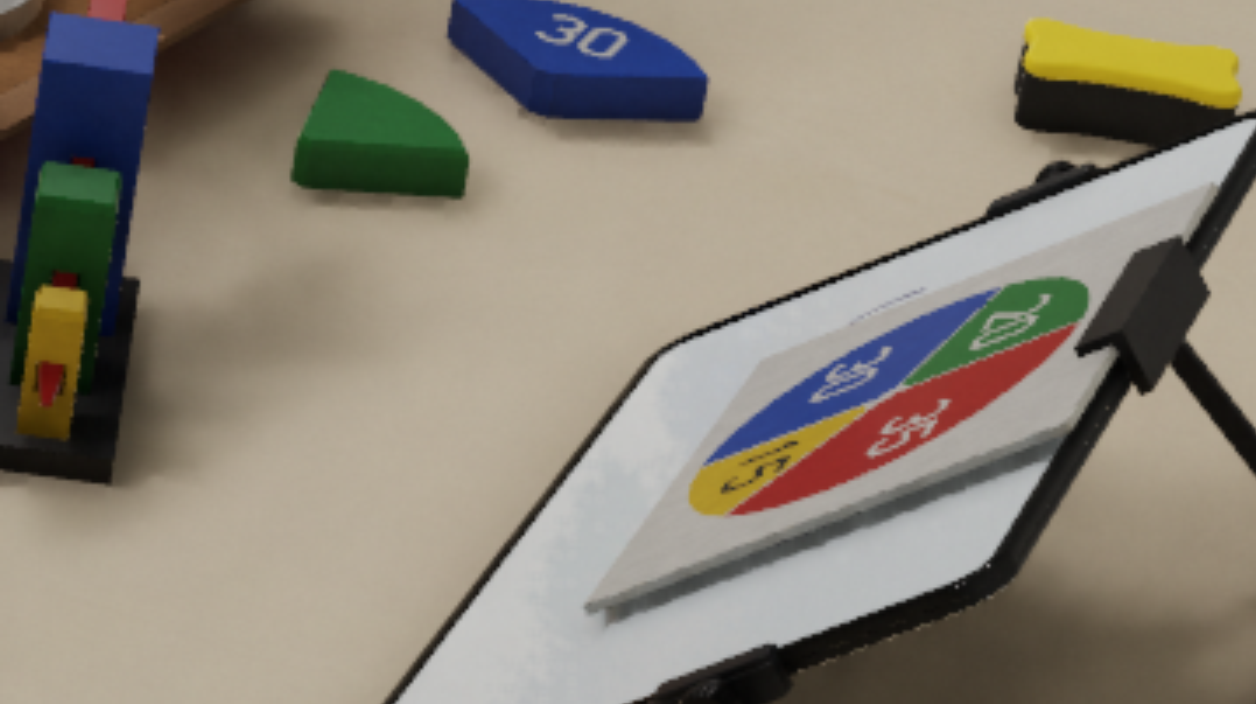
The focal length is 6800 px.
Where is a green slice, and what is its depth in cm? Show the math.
Pixel: (428, 159)
Edges: (301, 127), (461, 142)
Span in the image = sqrt((461 - 301)^2 + (142 - 127)^2) = 161 px
True span ≈ 4.7 cm
Distance from the camera = focal length * true span / span in the image = 6800 * 4.7 / 161 = 198.5 cm
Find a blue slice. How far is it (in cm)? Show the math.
Pixel: (540, 68)
Edges: (451, 42), (706, 85)
Span in the image = sqrt((706 - 451)^2 + (85 - 42)^2) = 259 px
True span ≈ 8.2 cm
Distance from the camera = focal length * true span / span in the image = 6800 * 8.2 / 259 = 215.3 cm
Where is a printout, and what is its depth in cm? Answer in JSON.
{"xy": [946, 415], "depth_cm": 170.1}
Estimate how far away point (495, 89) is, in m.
2.08
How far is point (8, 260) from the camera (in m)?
1.91
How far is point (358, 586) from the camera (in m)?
1.80
